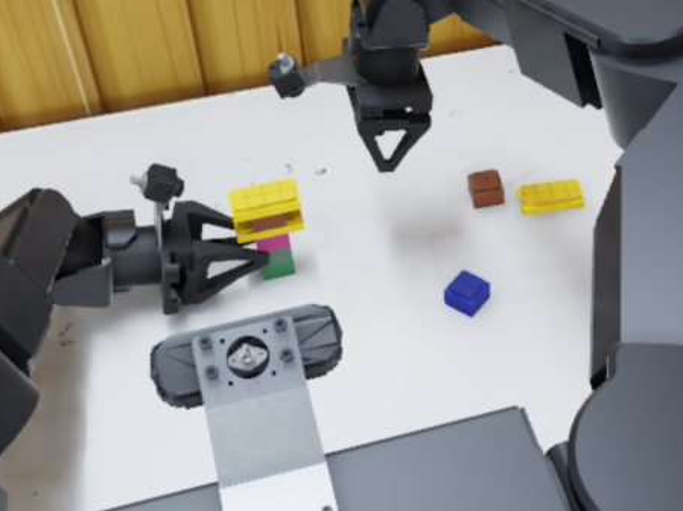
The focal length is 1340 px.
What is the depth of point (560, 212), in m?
1.355
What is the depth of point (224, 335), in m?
0.656
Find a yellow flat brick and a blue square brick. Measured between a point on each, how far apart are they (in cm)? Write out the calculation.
Yellow flat brick: at (239, 203), depth ≈ 123.8 cm
Blue square brick: at (473, 288), depth ≈ 125.2 cm
Gap in the image plane ≈ 23.1 cm
Depth gap = 125.2 - 123.8 = 1.4 cm
Total distance = √(gap in the image plane² + depth gap²) = √(23.1² + 1.4²) = 23.1 cm
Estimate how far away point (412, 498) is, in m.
0.640
